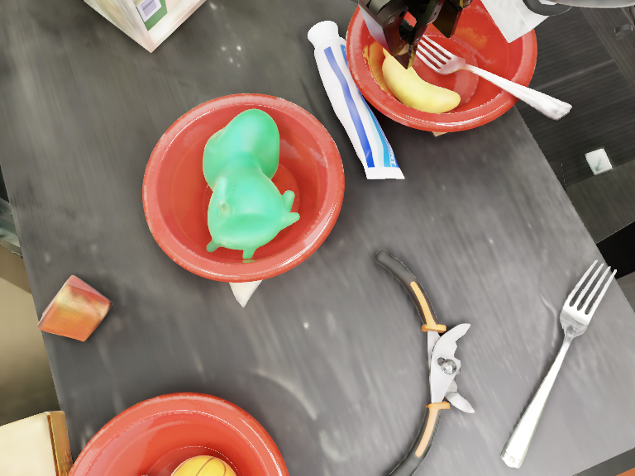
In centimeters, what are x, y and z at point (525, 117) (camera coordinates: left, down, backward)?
(-51.4, -29.7, -132.5)

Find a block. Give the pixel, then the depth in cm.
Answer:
(72,299), 45.5 cm

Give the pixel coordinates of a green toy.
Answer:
(255,215)

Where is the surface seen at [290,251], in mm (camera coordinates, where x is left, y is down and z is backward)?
(22, 11, -444)

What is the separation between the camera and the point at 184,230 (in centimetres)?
47.5

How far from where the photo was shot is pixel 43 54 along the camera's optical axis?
1.879ft

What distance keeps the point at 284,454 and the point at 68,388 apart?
0.652 feet

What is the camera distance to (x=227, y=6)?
1.905 ft

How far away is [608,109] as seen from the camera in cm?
132.2

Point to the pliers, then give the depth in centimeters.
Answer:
[443,353], 45.4 centimeters

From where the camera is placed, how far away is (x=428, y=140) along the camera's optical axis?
0.525m

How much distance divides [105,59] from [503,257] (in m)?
0.452

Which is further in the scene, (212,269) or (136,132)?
(136,132)

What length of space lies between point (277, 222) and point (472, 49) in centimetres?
28.7

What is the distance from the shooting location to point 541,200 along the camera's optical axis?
503mm

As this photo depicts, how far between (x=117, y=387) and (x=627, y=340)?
1.462 feet

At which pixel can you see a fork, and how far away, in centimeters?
(509,453), 43.9 centimeters

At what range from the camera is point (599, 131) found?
1306 mm

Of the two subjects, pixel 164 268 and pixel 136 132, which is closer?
pixel 164 268

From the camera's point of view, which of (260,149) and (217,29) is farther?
(217,29)

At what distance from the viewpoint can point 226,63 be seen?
0.560 meters
